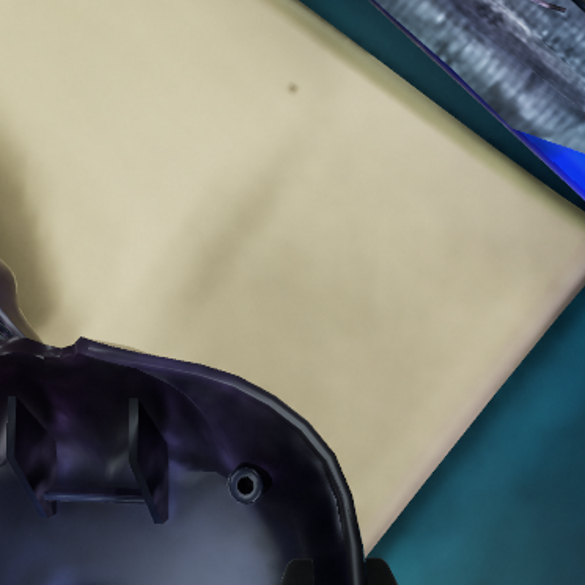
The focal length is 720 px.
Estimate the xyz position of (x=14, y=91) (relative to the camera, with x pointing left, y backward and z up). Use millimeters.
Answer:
(85, -216, 62)

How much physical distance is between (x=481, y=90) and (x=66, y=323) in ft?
0.464

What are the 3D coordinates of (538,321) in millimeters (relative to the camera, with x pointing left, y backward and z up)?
(-72, -212, -8)

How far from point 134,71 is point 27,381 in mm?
124

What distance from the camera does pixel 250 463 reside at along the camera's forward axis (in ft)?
0.362

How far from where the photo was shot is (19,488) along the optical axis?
12.7 cm

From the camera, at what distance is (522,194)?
20.7 cm

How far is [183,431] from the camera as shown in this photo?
0.119 m

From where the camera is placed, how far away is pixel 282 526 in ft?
0.385

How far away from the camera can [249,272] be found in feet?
0.717

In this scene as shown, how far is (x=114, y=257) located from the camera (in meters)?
0.222

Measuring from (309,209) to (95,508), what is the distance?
115mm

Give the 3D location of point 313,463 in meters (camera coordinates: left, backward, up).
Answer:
(-0.003, -0.101, -0.023)

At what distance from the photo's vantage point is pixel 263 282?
0.717 feet

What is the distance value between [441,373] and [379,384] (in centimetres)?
1.8

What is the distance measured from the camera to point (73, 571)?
0.125 m
